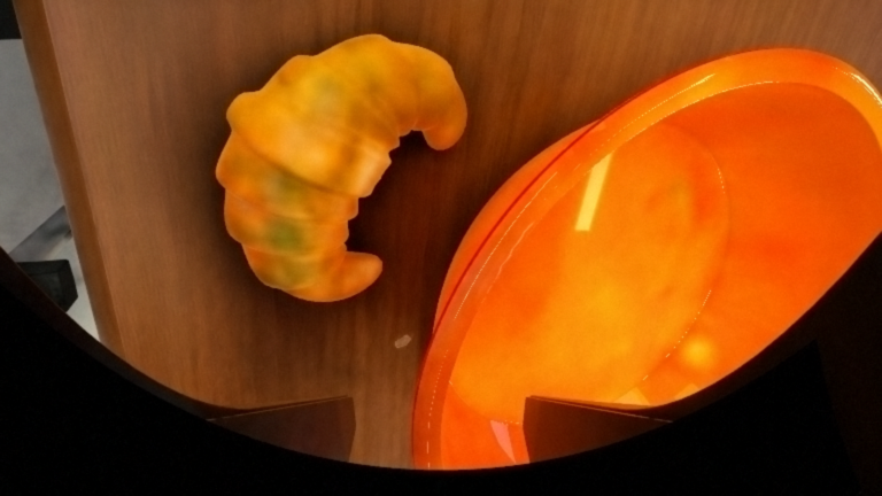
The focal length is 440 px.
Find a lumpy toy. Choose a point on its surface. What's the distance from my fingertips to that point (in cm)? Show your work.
Where the fingertips would meet: pixel (439, 410), depth ≈ 12.1 cm
Lumpy toy: pixel (348, 108), depth ≈ 8.3 cm
Forward = object depth - fingertip depth = 8.3 - 12.1 = -3.8 cm
Right of the fingertips ≈ -1.7 cm
Down from the fingertips ≈ -7.1 cm
Total distance = √(forward² + right² + down²) = √((-3.8)² + (-1.7)² + (-7.1)²) = 8.2 cm
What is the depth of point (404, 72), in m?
0.09
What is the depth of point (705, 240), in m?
0.17
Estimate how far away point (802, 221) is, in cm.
15.0
